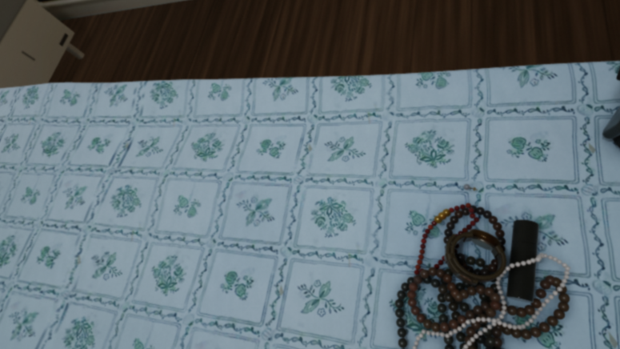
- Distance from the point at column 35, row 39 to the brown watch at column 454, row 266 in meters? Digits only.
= 1.707
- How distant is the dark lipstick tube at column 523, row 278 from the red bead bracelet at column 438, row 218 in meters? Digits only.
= 0.091
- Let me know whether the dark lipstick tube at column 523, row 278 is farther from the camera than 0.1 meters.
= yes
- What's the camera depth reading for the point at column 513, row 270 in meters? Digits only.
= 0.309
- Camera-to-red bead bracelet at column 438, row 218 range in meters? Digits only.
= 0.359
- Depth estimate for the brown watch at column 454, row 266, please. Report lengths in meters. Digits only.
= 0.319
